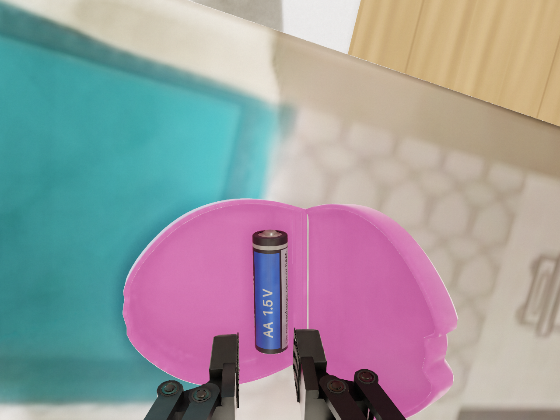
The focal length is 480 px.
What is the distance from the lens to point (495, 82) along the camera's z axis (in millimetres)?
1246

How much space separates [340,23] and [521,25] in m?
0.710

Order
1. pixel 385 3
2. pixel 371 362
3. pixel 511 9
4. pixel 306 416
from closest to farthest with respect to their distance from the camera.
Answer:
pixel 306 416
pixel 371 362
pixel 385 3
pixel 511 9

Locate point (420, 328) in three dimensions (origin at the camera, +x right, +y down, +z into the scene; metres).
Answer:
(0.044, 0.037, 0.151)

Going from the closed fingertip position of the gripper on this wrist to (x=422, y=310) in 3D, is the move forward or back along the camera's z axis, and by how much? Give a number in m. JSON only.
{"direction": "back", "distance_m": 0.024}

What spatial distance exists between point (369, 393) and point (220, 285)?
0.239 ft

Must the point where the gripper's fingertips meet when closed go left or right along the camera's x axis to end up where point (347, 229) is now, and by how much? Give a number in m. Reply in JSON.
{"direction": "right", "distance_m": 0.030}

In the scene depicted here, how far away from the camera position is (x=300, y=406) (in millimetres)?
155

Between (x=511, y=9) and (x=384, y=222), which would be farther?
(x=511, y=9)

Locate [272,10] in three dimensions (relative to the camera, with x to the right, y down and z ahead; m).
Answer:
(-0.012, -0.309, 0.746)

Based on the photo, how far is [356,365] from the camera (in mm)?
184

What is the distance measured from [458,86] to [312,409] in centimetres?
120.7

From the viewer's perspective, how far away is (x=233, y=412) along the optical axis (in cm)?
14.2

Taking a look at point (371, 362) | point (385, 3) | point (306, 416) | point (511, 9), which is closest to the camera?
point (306, 416)

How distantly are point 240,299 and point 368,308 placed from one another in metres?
0.051

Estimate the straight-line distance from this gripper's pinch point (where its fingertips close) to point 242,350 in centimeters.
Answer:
2.7

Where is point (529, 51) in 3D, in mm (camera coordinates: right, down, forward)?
(656, -415, 1267)

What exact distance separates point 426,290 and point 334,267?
5.5cm

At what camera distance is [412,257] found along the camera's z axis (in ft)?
0.459

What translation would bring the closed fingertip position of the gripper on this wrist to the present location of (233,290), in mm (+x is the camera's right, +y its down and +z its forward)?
(-13, -16, 17)

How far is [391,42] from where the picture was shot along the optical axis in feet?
3.656

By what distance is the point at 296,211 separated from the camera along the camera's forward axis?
185mm

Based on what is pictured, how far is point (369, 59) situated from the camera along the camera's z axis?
1.102m

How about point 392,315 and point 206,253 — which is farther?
point 206,253

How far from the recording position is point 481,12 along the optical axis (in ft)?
3.898

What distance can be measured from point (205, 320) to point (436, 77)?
1.133m
